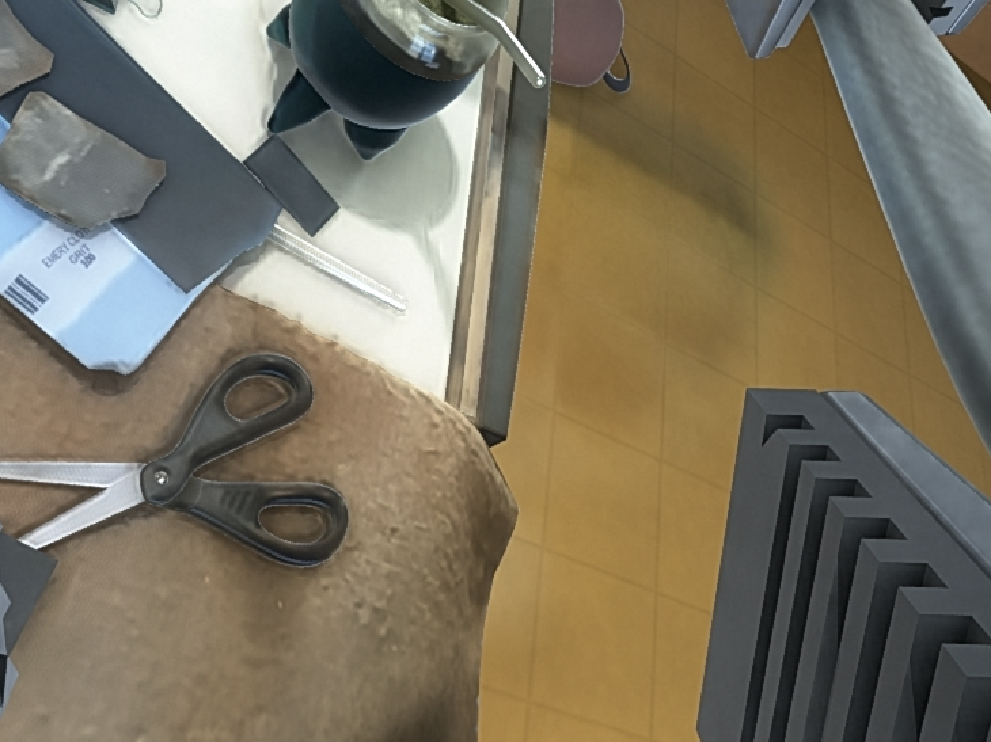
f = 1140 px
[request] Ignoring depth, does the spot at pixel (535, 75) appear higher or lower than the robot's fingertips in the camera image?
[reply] Higher
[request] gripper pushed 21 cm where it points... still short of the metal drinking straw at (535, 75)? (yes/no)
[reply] Yes
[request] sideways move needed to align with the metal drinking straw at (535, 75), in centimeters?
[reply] right by 5.4
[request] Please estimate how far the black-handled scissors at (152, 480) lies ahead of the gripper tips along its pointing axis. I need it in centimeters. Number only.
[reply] 35.8
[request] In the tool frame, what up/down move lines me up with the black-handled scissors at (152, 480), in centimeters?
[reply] down by 16.9
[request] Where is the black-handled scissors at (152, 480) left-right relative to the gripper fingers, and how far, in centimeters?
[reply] left by 10.0
